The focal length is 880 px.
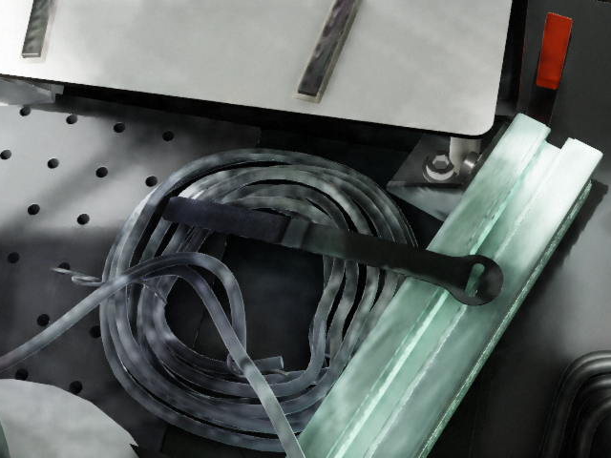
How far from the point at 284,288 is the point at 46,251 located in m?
0.113

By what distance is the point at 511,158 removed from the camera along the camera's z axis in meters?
0.356

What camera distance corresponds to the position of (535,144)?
359mm

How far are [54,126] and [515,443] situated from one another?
0.858ft

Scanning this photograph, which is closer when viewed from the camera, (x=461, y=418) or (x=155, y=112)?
(x=461, y=418)

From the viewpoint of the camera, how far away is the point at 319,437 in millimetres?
316

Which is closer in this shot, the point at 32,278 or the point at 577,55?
the point at 32,278

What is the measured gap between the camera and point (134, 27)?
39.5 centimetres

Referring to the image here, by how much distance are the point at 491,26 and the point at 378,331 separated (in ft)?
0.470

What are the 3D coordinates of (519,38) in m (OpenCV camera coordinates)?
(0.098, -0.087, 0.405)

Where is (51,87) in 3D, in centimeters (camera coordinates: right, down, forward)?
(-12.6, -7.0, 44.0)

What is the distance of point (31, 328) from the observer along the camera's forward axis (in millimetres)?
390

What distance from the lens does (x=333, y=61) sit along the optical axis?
375 mm

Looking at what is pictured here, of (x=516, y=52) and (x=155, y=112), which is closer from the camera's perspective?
(x=516, y=52)

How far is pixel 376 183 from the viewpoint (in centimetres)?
40.4

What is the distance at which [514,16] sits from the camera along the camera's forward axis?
16.05 inches

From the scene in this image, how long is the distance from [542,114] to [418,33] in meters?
0.070
